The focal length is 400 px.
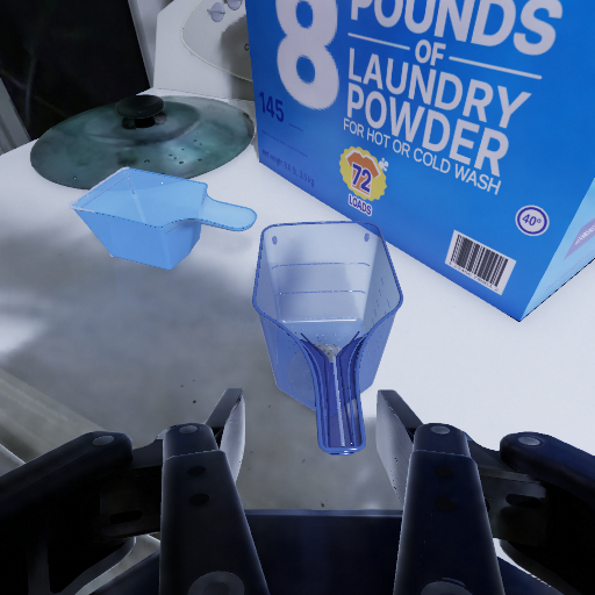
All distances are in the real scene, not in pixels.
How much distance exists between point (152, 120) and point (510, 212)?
1.272ft

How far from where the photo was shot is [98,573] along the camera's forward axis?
0.279 feet

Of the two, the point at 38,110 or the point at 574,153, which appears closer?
the point at 574,153

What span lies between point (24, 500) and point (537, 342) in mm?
254

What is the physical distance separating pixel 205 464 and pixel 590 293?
29.0 centimetres

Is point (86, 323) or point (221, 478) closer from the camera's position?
point (221, 478)

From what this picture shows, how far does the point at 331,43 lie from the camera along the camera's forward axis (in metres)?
0.262

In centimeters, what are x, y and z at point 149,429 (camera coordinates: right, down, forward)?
(-7.7, 6.8, 20.9)

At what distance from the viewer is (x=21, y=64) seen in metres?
1.500

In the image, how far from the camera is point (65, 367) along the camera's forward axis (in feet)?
0.772

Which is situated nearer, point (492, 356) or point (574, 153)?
point (574, 153)

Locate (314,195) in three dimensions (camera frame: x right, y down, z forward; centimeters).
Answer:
(1.5, -9.0, 35.8)

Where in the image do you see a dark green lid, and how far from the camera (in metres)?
[74, 153], 0.407 metres

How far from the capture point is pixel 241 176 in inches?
15.44

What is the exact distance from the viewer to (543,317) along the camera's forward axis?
0.253m

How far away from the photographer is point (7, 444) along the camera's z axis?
0.778 ft

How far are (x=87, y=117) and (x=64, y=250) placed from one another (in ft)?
0.795

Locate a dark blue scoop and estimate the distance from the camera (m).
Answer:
[300,287], 0.241 m

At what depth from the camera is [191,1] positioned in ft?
1.759
